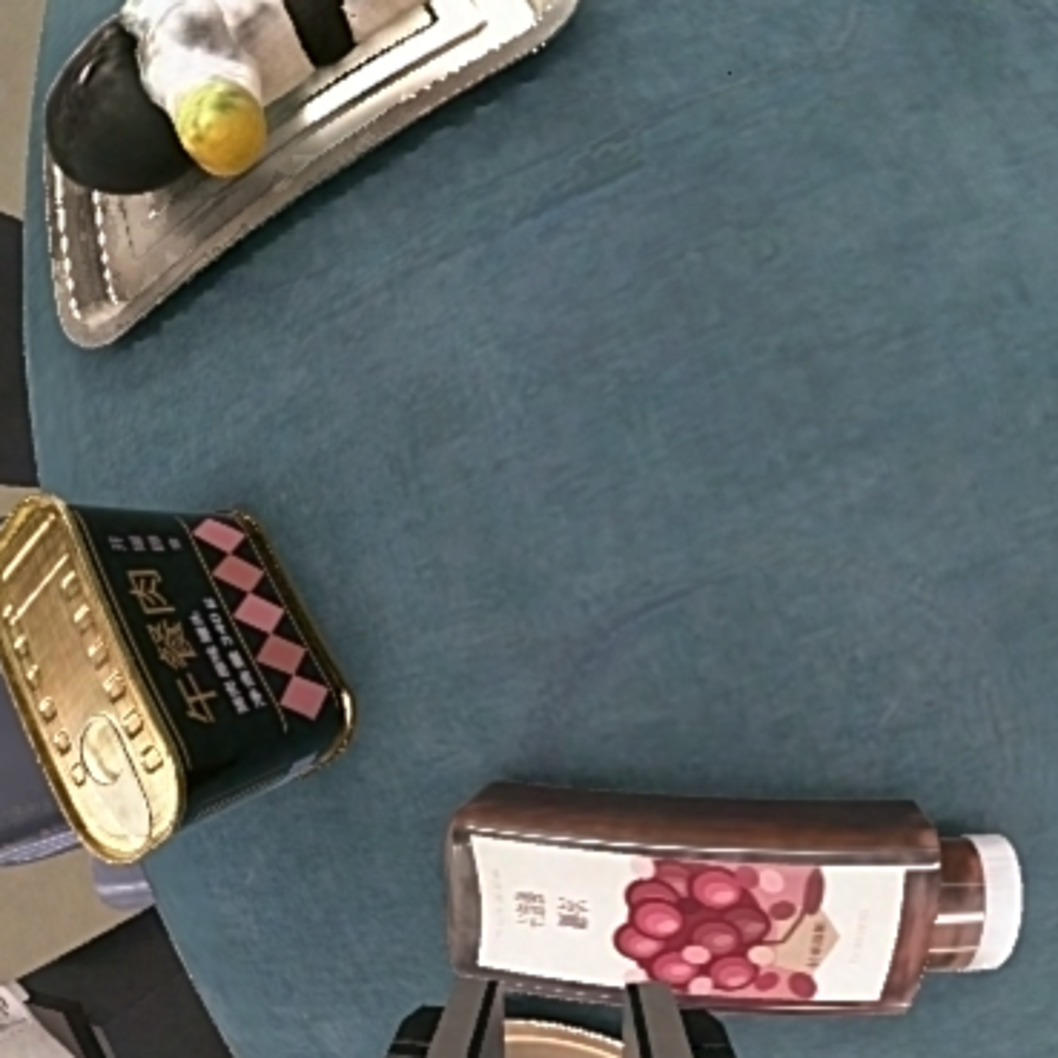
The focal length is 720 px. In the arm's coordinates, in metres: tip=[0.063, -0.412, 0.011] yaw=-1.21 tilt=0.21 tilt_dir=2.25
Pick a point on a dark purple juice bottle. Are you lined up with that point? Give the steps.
Dark purple juice bottle: at (560, 852)
Where the gripper would land: (633, 852)
Error right in the image ≈ -0.019 m
Error up in the image ≈ -0.001 m
Image right, in the arm's axes = (cos(yaw), sin(yaw)) = (cos(-1.21), sin(-1.21)) = (0.353, -0.936)
Image up, in the arm's axes = (-sin(yaw), cos(yaw)) = (0.936, 0.353)
Move = error right × image right + error up × image up = -0.019 × (0.353, -0.936) + (-0.001) × (0.936, 0.353) = (-0.008, 0.017) m
New position = tip + move = (0.063, -0.412) + (-0.008, 0.017) = (0.055, -0.395) m
Length of the move = √((-0.008)² + 0.017²) = 0.019 m
Lined up (within 0.02 m)? 0.019 < 0.02, so yes
